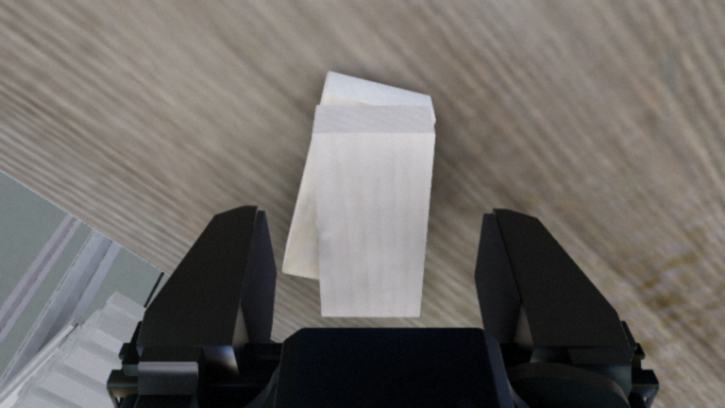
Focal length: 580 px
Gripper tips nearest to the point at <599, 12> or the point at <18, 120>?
The point at <599, 12>.
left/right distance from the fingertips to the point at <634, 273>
Right by 0.089 m.
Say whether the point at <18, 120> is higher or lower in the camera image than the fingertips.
Higher.
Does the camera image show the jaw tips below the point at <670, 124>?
Yes.
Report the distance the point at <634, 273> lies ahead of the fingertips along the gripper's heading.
~0.033 m.
